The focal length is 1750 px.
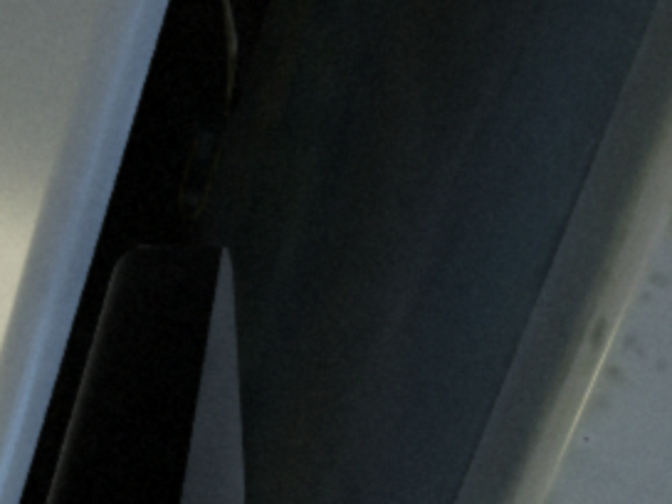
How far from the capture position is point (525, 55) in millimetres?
426

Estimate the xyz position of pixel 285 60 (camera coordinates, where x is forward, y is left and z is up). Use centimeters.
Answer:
(101.4, 2.9, 11.0)

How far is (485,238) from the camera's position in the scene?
0.416 meters

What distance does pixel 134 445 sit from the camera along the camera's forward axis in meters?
0.085

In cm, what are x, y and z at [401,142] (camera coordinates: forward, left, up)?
(56.4, -2.1, 3.5)

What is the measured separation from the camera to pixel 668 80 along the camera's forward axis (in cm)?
30.9

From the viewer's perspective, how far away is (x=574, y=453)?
0.331 meters

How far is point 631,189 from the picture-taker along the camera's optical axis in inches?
12.34

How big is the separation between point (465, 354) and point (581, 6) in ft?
0.275

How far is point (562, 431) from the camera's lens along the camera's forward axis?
12.97 inches

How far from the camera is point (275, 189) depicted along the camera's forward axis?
889 millimetres

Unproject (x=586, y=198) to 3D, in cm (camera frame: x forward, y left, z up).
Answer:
(33.9, -4.9, 1.0)

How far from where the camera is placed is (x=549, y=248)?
359 millimetres
